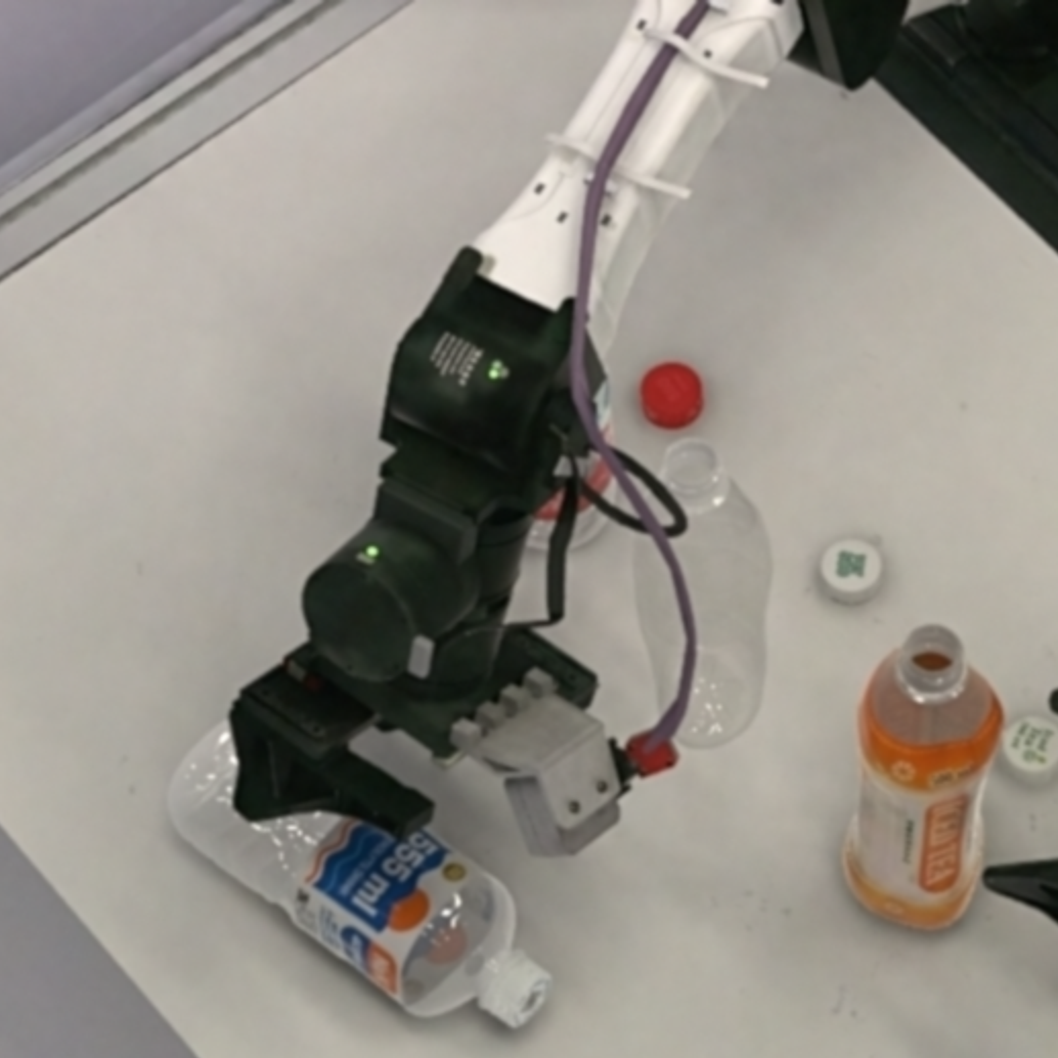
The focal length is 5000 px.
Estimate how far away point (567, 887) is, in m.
2.357
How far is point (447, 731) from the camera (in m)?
2.201
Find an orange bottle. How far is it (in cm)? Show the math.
Pixel: (909, 776)
Edge pixels: (859, 763), (984, 785)
Apparent size = √((984 − 859)² + (785 − 763)²) = 127 px
Actual size ≈ 5.7 cm
Depth = focal length × actual size / apparent size = 5000 × 5.7 / 127 = 224.4 cm
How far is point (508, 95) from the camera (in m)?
2.569
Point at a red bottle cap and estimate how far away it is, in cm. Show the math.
Pixel: (668, 408)
Edge pixels: (672, 362), (672, 429)
Apparent size = 429 − 362 = 67 px
Actual size ≈ 3.3 cm
Depth = focal length × actual size / apparent size = 5000 × 3.3 / 67 = 246.3 cm
